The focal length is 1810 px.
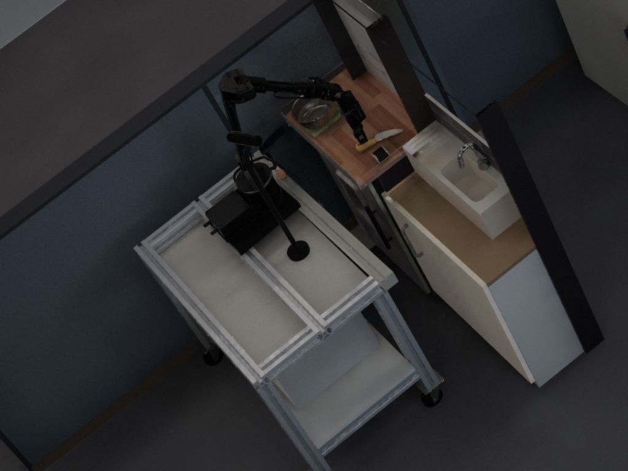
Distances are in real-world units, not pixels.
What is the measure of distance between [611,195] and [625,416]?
728 millimetres

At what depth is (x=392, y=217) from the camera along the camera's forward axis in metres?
5.18

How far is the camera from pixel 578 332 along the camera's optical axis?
15.051 feet

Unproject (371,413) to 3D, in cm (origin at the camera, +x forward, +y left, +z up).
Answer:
(459.6, -14.7, -45.0)

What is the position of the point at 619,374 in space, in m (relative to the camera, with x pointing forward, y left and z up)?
(4.572, -0.770, -0.350)

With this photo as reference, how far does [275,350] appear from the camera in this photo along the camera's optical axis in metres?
4.41

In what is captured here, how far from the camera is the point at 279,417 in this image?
4424 millimetres

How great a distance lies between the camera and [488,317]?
452.0 cm

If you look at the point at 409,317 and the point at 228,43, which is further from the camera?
the point at 228,43

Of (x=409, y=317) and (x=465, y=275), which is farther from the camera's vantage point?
(x=409, y=317)

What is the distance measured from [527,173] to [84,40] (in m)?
2.54

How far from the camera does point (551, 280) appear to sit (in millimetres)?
4446

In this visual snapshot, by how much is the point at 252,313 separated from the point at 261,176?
0.35m

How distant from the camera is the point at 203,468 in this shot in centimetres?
489.1

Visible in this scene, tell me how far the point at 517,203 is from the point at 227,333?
0.79 meters

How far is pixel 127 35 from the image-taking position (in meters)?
6.24
